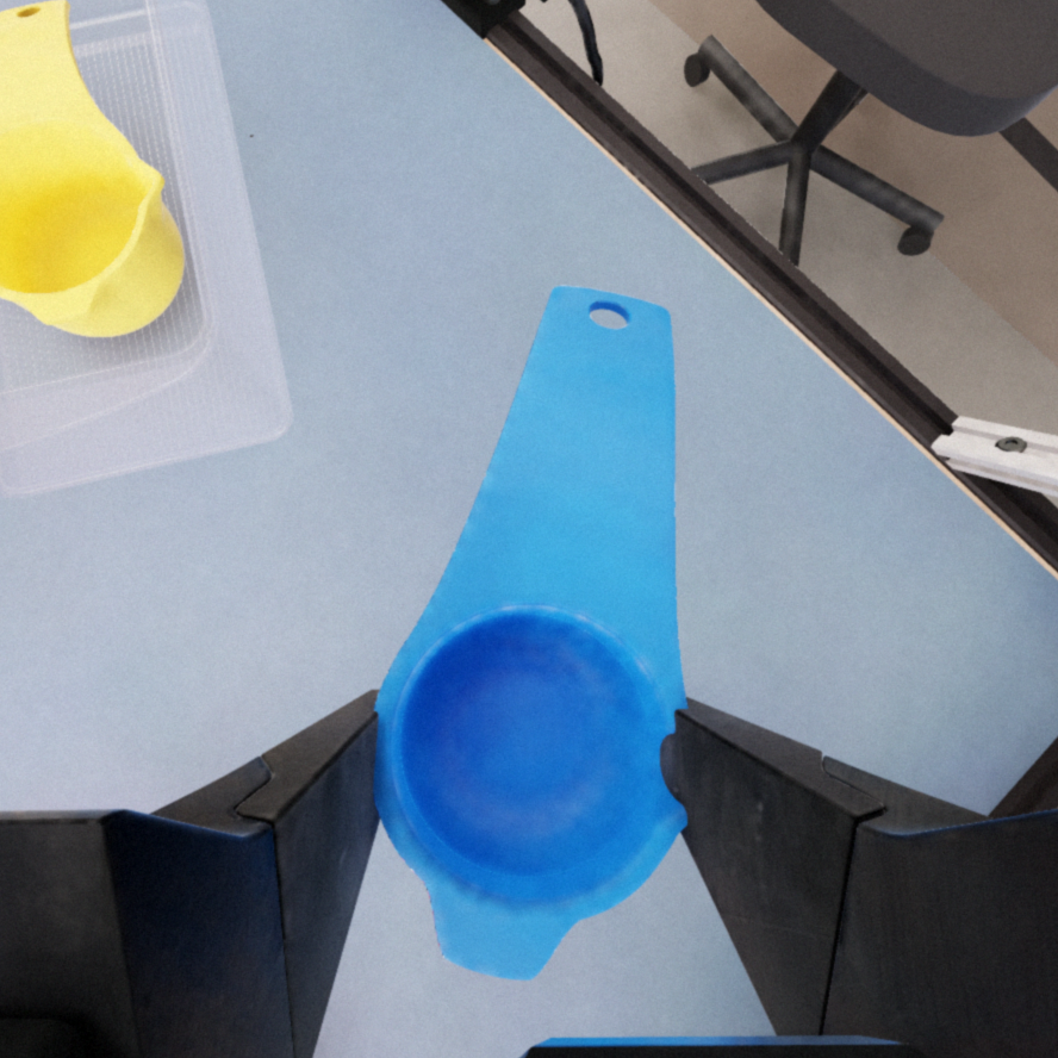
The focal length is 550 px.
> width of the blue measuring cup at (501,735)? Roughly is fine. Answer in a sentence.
Width-wise, the blue measuring cup at (501,735) comes in at 0.05 m.
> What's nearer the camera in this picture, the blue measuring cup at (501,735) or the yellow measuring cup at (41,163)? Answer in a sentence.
Measured from the camera, the closer of the blue measuring cup at (501,735) and the yellow measuring cup at (41,163) is the blue measuring cup.
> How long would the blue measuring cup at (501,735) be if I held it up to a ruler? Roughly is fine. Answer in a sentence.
The object referred to as the blue measuring cup at (501,735) is roughly 0.11 m long.
